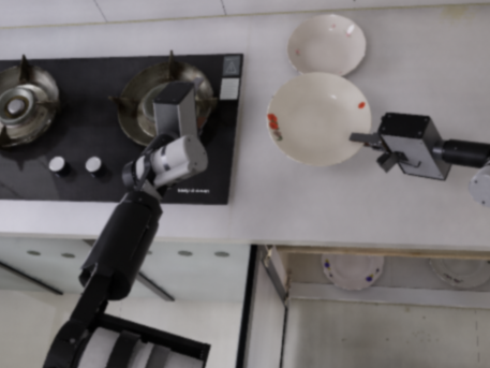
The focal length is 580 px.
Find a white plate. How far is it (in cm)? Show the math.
Position in the image: (330, 104)
Endpoints: (267, 119), (372, 119)
Apparent size = 372 − 267 = 105 px
Actual size ≈ 20.3 cm
Depth = focal length × actual size ÷ apparent size = 580 × 20.3 ÷ 105 = 112.1 cm
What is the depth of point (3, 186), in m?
1.400
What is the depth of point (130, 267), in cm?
65.9
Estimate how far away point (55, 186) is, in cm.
137.5
